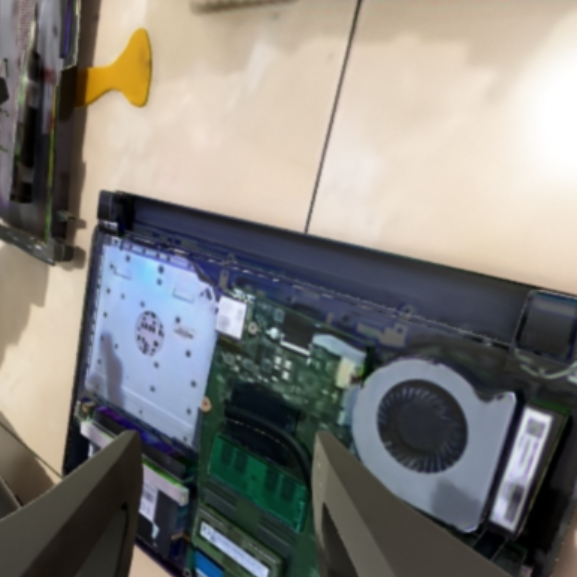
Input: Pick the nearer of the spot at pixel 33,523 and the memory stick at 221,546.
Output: the spot at pixel 33,523
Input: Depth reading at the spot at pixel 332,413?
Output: around 25.9 cm
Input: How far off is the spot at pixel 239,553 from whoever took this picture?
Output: around 28.7 cm
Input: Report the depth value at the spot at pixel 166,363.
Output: around 34.2 cm
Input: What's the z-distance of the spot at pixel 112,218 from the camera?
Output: around 35.9 cm
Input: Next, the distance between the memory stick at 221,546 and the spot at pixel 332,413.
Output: around 11.2 cm
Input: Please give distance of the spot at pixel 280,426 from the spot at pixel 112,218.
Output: around 18.8 cm
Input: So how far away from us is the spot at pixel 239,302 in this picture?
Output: around 29.3 cm
